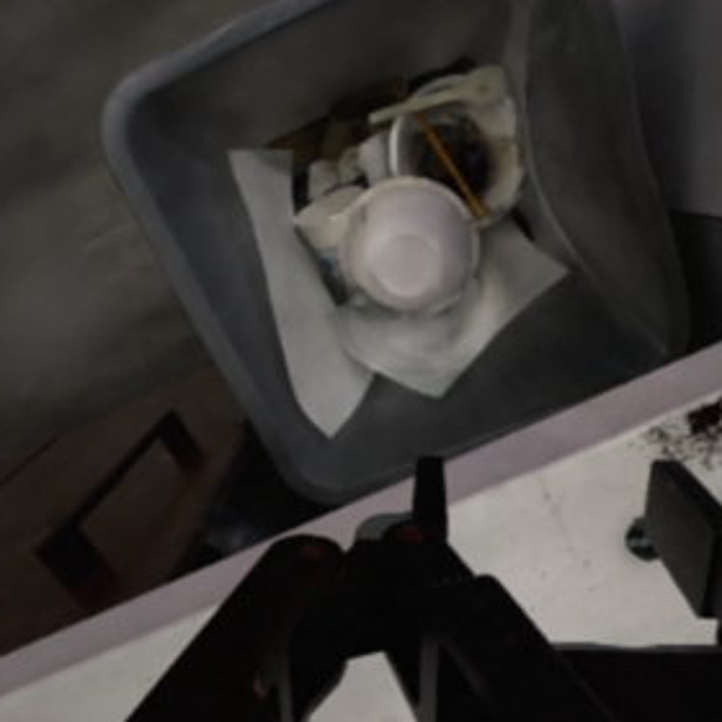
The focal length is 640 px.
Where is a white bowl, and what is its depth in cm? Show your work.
Pixel: (411, 246)
Opposite edges: (381, 301), (440, 183)
Size in the image = sqrt((440 - 381)^2 + (301 - 183)^2) = 132 px
Real size: about 13.9 cm
Depth = focal length * real size / size in the image = 640 * 13.9 / 132 = 67.4 cm
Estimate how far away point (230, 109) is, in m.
0.592
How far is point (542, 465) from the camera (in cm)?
24.5
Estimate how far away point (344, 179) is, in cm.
72.5
